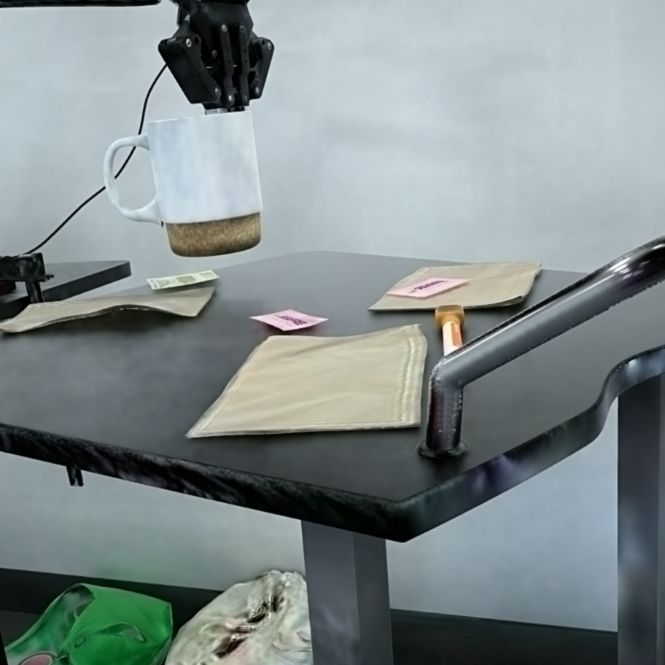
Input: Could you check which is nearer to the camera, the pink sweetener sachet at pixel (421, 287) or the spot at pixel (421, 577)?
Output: pink sweetener sachet at pixel (421, 287)
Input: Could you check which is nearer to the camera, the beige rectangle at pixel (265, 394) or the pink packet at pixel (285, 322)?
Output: beige rectangle
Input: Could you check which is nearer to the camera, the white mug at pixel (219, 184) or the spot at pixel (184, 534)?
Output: white mug at pixel (219, 184)
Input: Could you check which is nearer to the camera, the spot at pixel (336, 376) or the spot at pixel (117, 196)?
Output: spot at pixel (336, 376)
